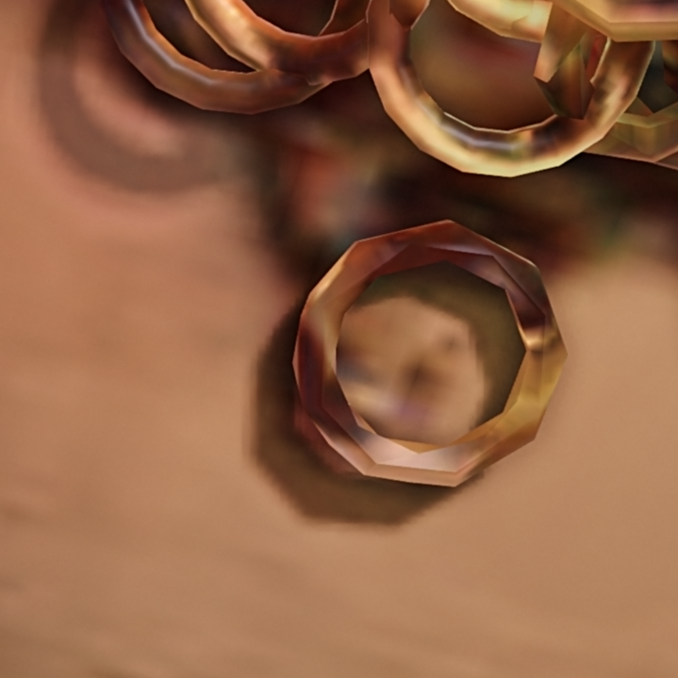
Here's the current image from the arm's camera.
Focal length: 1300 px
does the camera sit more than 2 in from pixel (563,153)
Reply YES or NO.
YES
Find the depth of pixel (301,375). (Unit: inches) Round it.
It's roughly 5 in from the lens.
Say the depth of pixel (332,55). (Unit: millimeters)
It's 117 mm away.
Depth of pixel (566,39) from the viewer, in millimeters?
Close to 112 mm.
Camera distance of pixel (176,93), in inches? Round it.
5 in, roughly.
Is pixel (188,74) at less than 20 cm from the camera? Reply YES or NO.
YES
